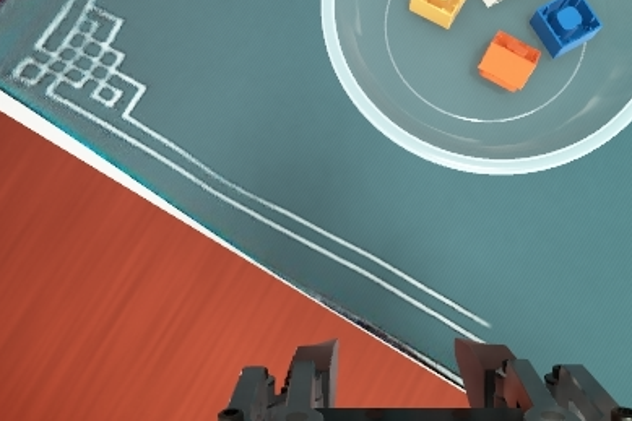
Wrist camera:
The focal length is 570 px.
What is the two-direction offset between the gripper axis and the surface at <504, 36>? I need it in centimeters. right 8.3 / up 16.0
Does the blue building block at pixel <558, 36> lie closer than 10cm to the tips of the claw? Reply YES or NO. NO
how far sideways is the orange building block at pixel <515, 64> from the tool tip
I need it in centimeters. right 8.5
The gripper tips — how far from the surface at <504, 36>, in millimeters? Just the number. 251
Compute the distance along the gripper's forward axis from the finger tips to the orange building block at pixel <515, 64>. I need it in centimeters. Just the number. 14.9
